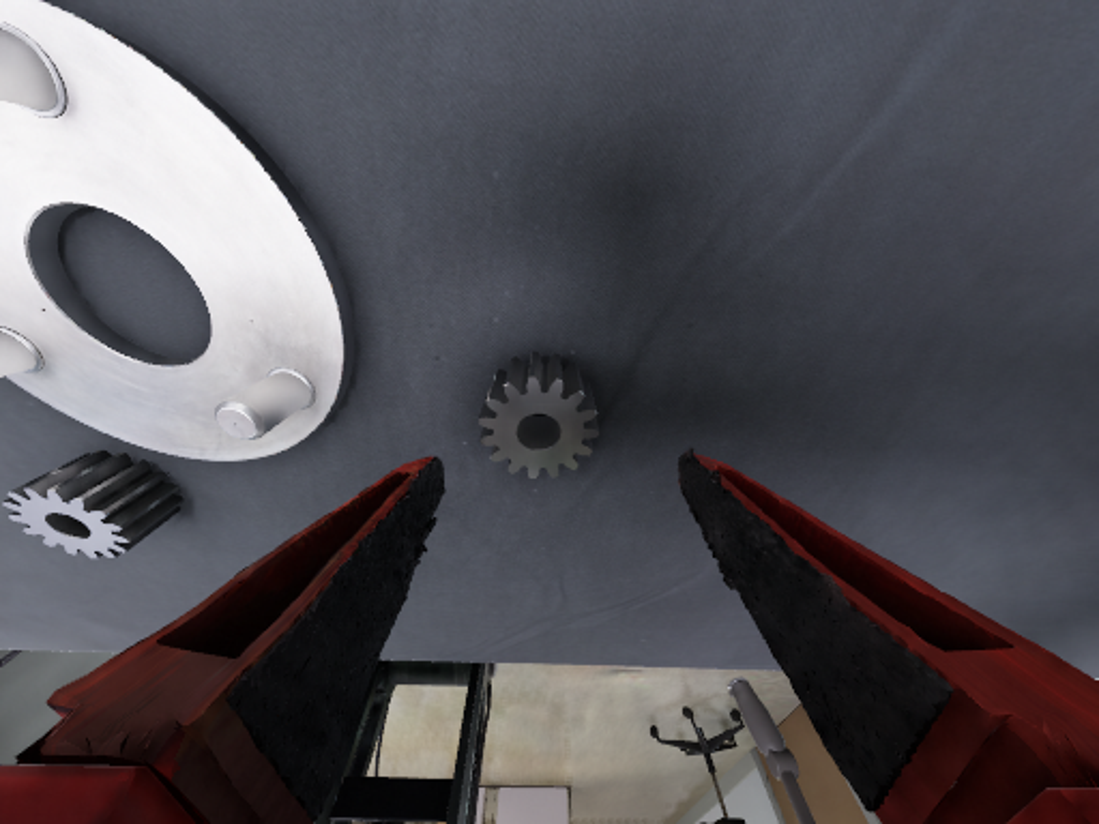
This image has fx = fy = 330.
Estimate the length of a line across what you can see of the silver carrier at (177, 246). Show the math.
Real span: about 13.2 cm
Opposite edges: (177, 71), (177, 454)
Span in the image = 454 - 71 = 383 px
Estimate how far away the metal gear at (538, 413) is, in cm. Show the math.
Real span: about 4.6 cm
Opposite edges: (538, 351), (538, 475)
Span in the image = 475 - 351 = 124 px
Depth = focal length * real span / span in the image = 330 * 4.6 / 124 = 12.2 cm
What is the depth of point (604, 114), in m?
0.092
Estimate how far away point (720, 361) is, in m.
0.129
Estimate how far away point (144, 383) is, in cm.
12.3
